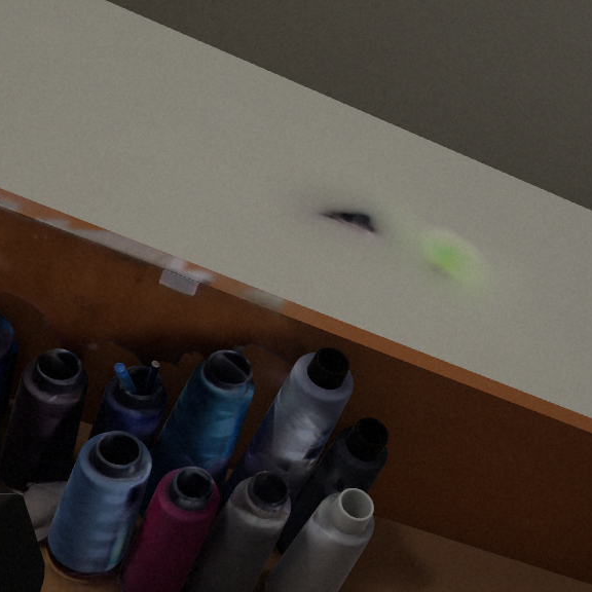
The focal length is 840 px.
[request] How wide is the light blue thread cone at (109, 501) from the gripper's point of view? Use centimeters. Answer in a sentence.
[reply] A gripper closing on the light blue thread cone at (109, 501) needs an opening of about 5.3 centimetres.
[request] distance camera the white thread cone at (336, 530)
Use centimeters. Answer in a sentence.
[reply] From the viewpoint of this photo, the white thread cone at (336, 530) is 59.7 centimetres away.
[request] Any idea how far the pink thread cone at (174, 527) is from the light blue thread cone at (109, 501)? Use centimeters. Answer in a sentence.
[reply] distance from the pink thread cone at (174, 527) to the light blue thread cone at (109, 501) is roughly 4.7 centimetres
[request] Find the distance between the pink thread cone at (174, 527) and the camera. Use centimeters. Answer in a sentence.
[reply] The pink thread cone at (174, 527) appears at a camera distance of 55.7 centimetres.
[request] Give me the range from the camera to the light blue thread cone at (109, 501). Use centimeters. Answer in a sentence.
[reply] From the lens, the light blue thread cone at (109, 501) is about 55.8 centimetres away.
